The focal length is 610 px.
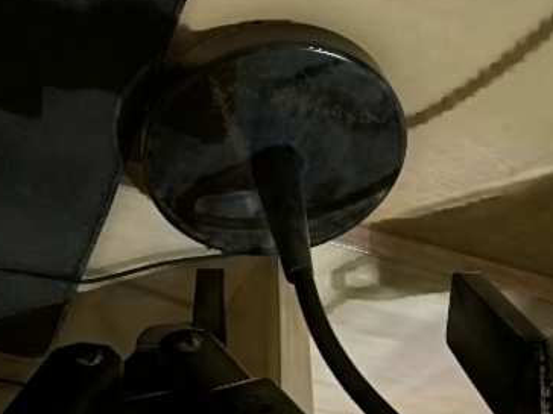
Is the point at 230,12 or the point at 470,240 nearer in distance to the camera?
the point at 230,12

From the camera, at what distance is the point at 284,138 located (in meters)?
0.265

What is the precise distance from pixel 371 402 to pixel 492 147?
0.554ft

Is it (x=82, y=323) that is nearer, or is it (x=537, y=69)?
(x=537, y=69)

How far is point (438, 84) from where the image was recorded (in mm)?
285

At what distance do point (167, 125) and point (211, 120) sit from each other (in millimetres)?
19

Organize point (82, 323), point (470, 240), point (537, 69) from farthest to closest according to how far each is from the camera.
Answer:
point (82, 323) → point (470, 240) → point (537, 69)

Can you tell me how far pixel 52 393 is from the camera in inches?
3.92

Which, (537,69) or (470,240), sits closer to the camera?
(537,69)

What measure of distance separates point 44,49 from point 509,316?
0.209 m

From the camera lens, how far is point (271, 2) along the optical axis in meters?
0.249

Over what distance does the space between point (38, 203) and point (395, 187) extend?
189 millimetres

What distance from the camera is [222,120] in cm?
25.5

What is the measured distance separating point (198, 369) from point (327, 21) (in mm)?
186

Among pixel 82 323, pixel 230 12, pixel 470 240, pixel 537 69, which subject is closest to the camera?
pixel 230 12

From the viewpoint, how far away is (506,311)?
0.145 metres

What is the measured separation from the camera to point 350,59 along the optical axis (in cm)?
24.7

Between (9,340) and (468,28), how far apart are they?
1.160 ft

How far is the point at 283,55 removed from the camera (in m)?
0.241

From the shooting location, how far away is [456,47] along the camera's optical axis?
10.66 inches

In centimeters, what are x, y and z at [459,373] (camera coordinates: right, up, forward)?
(12.9, -11.9, 46.7)

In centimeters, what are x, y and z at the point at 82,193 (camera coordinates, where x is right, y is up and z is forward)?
(-9.8, 0.7, 30.1)

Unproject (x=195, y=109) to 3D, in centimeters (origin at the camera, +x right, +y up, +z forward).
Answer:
(-3.4, 4.0, 25.1)
